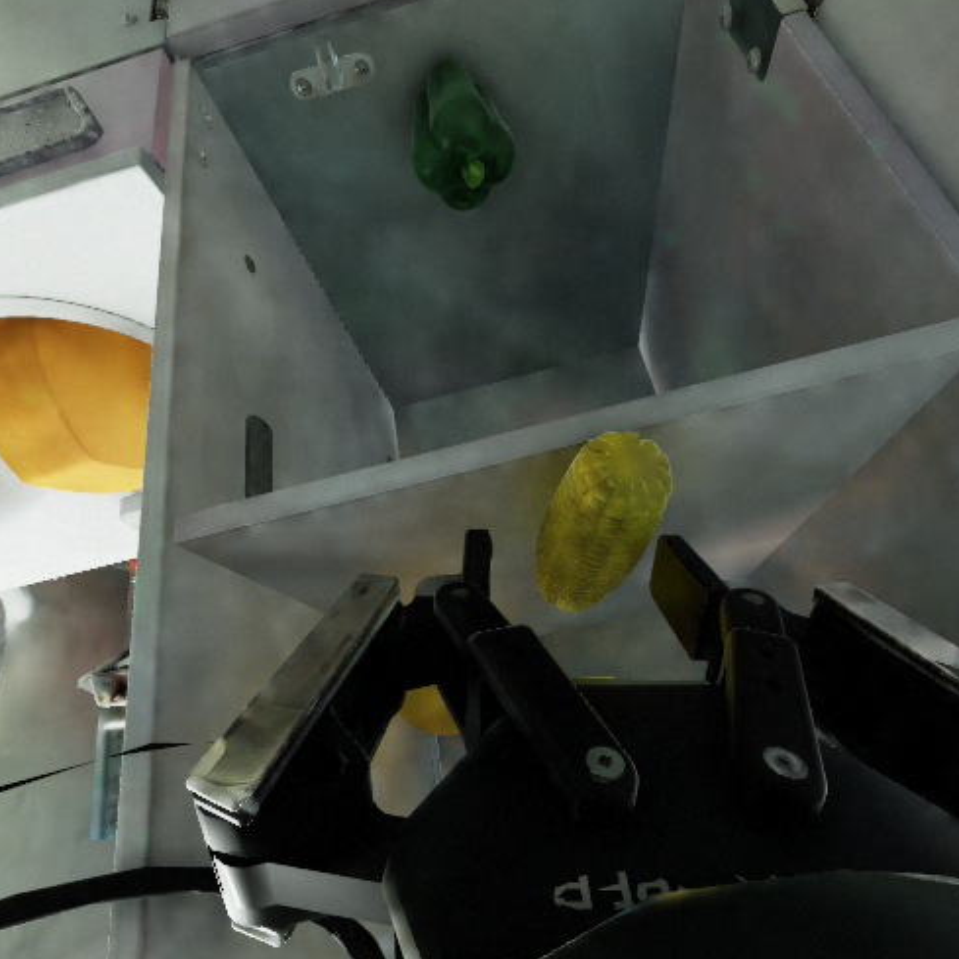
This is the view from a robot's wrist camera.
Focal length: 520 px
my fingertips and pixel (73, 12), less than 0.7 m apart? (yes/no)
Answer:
yes
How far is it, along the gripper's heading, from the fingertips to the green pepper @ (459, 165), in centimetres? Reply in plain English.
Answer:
The forward distance from the fingertips along the tool axis to the green pepper @ (459, 165) is 15.3 cm.
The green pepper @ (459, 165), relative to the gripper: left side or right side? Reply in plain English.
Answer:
With the gripper as reference, the green pepper @ (459, 165) sits to the left.
